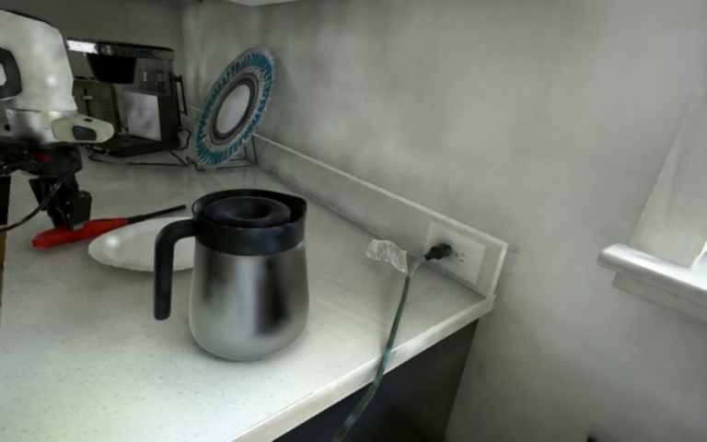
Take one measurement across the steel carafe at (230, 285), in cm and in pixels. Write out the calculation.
Physical span ≈ 21.2 cm
Endpoints: (230, 189), (230, 358)
Span in pixels = 358 - 189 = 169 px
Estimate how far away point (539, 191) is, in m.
0.56
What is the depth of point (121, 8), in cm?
153.4
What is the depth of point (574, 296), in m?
0.55
